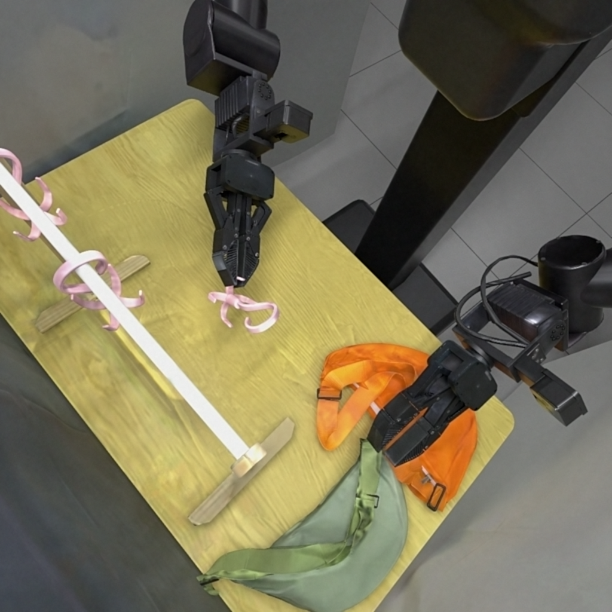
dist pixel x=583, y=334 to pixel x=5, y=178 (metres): 0.691
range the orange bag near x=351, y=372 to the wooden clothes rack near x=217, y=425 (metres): 0.500
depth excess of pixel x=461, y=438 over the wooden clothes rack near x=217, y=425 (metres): 0.494
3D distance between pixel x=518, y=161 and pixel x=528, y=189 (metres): 0.159
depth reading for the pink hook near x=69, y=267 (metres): 0.369
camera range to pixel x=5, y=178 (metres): 0.393
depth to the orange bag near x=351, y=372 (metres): 0.818
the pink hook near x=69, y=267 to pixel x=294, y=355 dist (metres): 0.537
